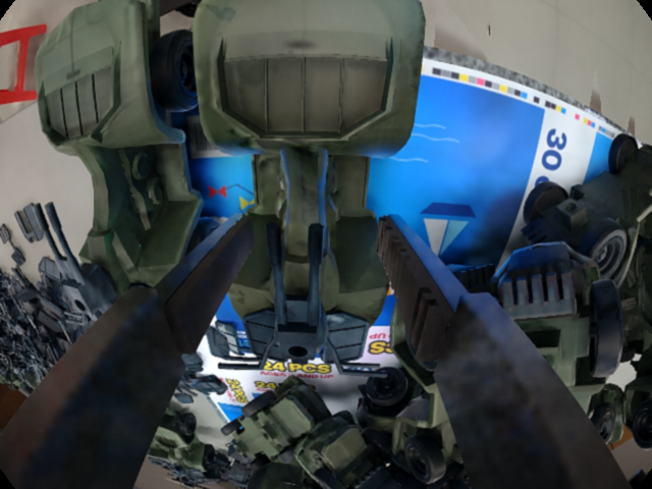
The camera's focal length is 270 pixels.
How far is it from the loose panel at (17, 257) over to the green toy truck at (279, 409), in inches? 16.2 in
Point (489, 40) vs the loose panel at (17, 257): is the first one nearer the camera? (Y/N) N
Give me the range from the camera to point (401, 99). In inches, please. 3.1 in
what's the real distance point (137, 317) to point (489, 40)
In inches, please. 41.3 in
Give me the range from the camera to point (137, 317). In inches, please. 1.3 in
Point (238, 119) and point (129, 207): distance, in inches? 3.3 in
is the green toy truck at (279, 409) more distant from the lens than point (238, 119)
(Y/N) Y
